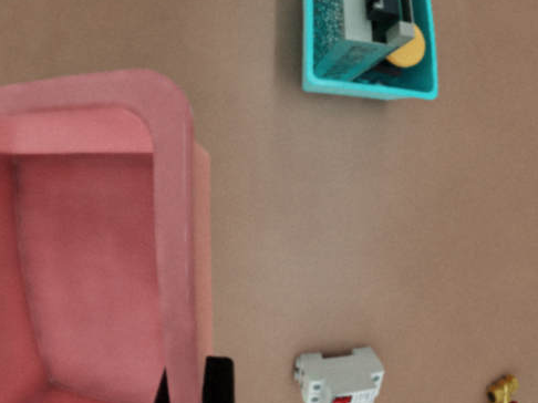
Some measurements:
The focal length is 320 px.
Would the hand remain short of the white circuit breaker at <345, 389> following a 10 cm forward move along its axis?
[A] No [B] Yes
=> B
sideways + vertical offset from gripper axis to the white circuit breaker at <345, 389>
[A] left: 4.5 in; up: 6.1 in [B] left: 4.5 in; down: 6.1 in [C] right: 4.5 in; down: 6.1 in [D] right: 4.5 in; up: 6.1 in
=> C
